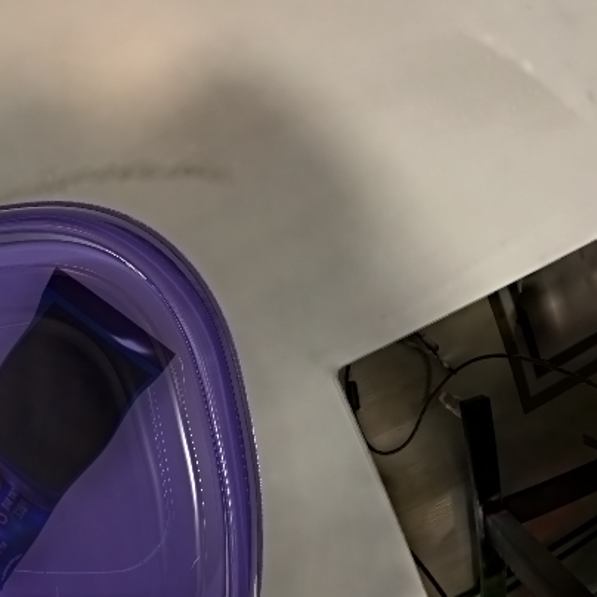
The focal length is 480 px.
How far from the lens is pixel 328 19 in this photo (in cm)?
16.6

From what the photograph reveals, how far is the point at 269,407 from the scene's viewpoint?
0.539ft

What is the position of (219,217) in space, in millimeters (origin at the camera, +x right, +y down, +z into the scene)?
(-27, -28, 162)

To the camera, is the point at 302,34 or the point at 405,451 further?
the point at 405,451

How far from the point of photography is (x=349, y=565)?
16.8 cm

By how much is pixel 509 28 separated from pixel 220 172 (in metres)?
0.141

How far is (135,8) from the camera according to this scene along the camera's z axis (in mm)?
158

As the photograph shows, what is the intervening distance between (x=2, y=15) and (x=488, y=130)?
0.671ft

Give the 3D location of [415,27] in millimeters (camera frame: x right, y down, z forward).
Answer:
(48, -111, 169)

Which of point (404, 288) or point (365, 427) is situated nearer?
point (404, 288)

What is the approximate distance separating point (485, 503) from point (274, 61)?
110.4 cm

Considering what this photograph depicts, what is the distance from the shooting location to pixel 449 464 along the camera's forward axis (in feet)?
3.692

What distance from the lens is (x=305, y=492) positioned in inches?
6.53

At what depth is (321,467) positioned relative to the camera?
16.6 cm

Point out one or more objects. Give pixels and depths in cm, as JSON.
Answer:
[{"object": "purple lid", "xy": [15, 485], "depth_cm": 11.7}]

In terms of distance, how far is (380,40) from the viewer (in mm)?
168

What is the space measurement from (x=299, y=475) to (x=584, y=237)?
153 millimetres
